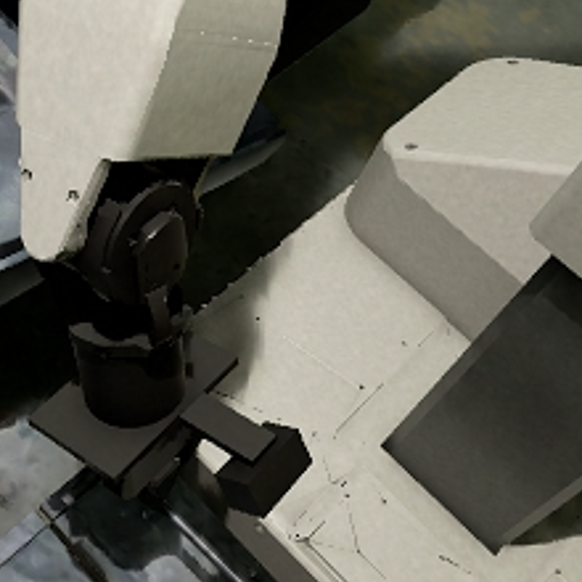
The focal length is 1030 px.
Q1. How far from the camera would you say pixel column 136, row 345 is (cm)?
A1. 51.0 cm

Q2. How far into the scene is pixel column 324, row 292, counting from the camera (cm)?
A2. 95.5 cm

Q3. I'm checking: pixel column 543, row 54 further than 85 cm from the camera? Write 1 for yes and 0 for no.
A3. 1

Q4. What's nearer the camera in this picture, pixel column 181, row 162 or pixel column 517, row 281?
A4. pixel column 181, row 162

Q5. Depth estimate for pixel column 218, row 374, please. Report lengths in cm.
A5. 58.2 cm

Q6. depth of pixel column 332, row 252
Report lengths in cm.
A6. 98.1 cm

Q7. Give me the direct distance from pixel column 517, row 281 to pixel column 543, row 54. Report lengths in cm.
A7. 84.0 cm

